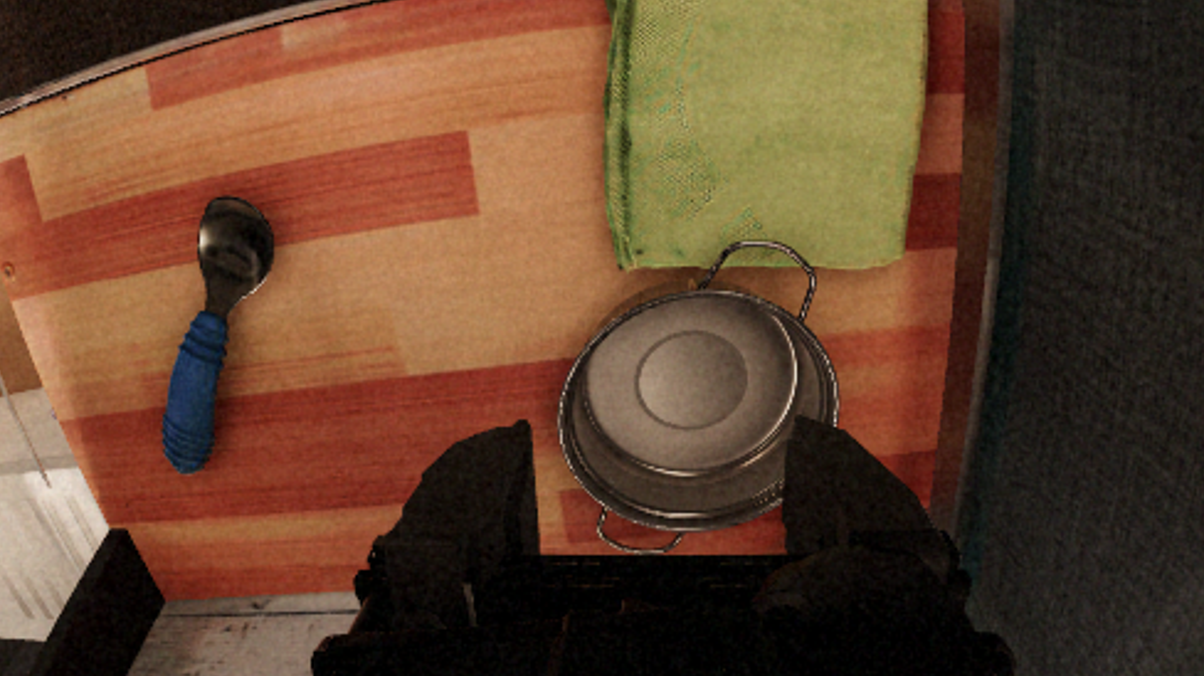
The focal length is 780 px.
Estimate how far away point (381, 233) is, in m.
0.259
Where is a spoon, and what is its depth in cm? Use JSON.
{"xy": [191, 435], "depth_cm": 27.8}
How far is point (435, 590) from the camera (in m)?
0.109
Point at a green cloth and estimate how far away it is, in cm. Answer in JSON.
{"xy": [738, 144], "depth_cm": 24.1}
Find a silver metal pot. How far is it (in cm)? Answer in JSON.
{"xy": [640, 405], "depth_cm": 29.9}
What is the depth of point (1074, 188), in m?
0.241
